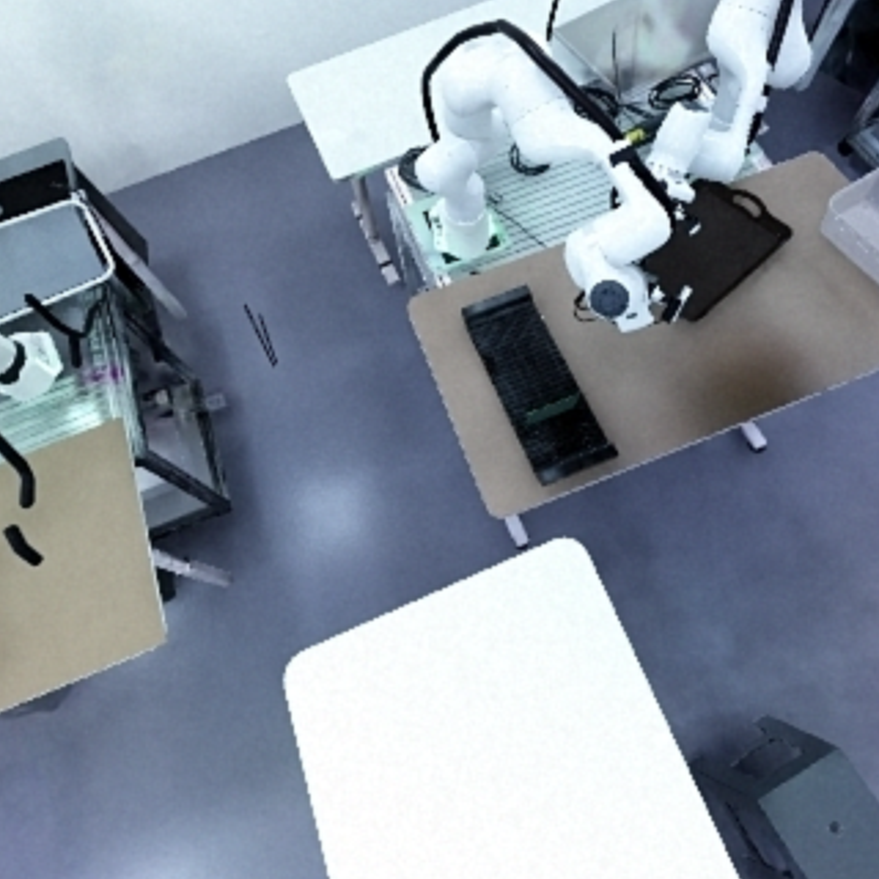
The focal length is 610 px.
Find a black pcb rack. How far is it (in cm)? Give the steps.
Position in the image: (528, 372)
Endpoints: (493, 296), (580, 471)
Span in pixels = √((580 - 493)² + (471 - 296)²) = 195 px
True span ≈ 47.7 cm
Distance from the camera = focal length × true span / span in pixels = 610 × 47.7 / 195 = 149.2 cm
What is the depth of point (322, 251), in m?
2.851
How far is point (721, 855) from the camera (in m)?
1.049
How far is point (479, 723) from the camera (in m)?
1.165
